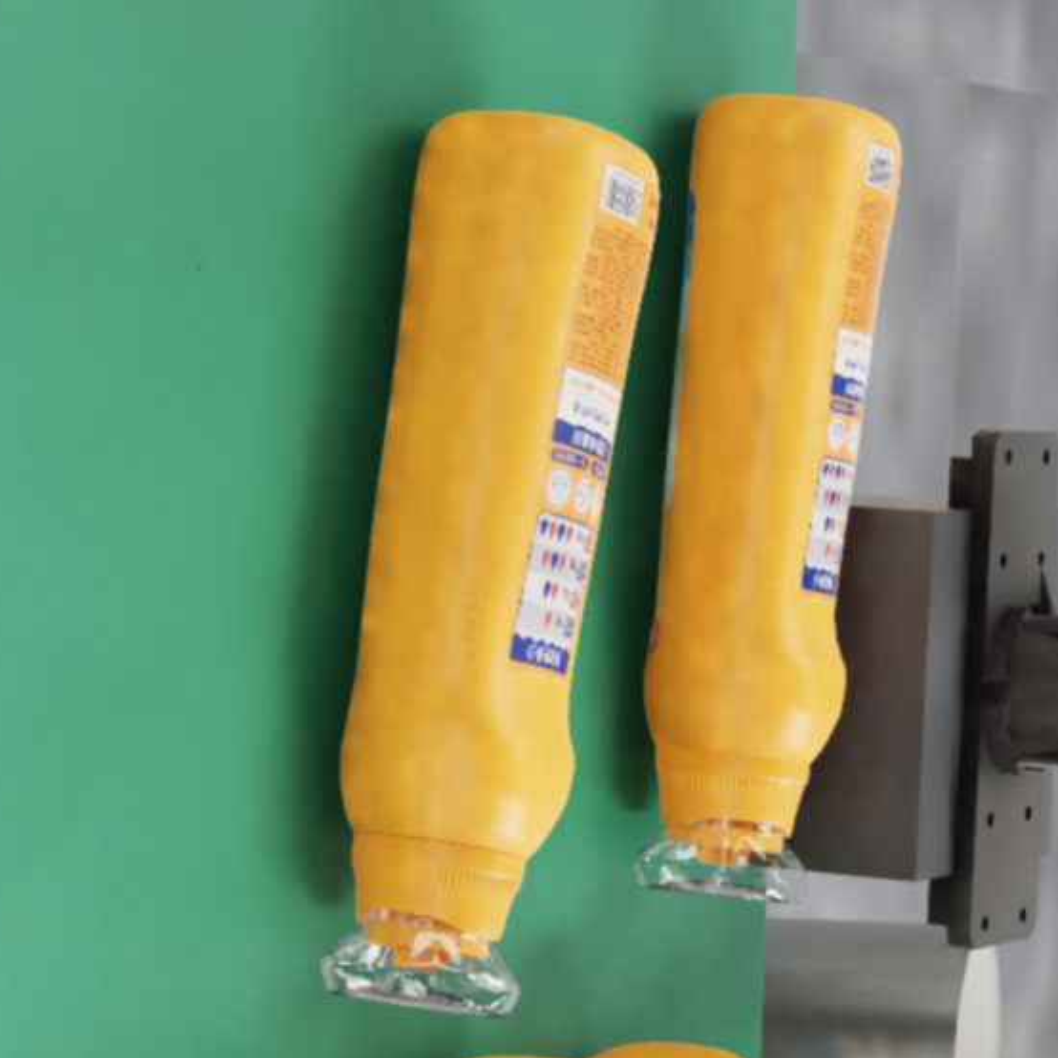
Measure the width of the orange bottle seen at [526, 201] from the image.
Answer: Around 0.08 metres.
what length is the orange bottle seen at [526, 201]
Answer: Around 0.26 metres.
